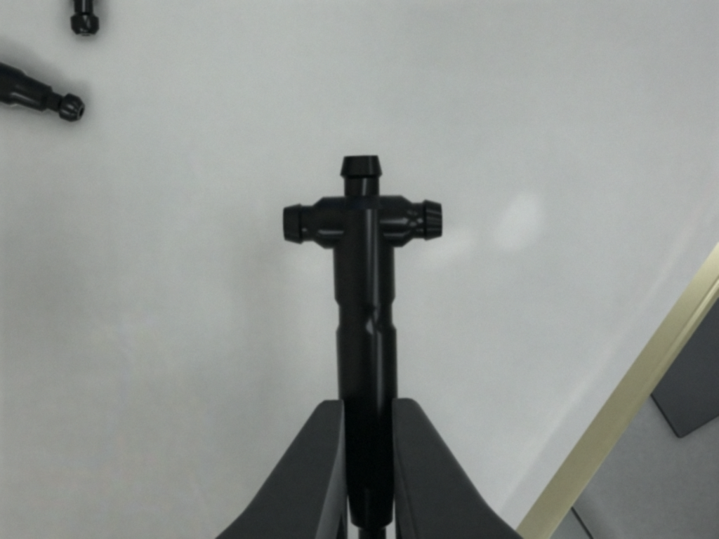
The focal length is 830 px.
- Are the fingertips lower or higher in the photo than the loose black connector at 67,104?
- In the photo, the fingertips appear lower than the loose black connector at 67,104.
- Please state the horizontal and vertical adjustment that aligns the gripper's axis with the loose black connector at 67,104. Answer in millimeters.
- It's 63 mm to the left and 19 mm up in the gripper's frame.
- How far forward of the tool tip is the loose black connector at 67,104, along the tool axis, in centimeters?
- 8.0 cm along the approach axis.
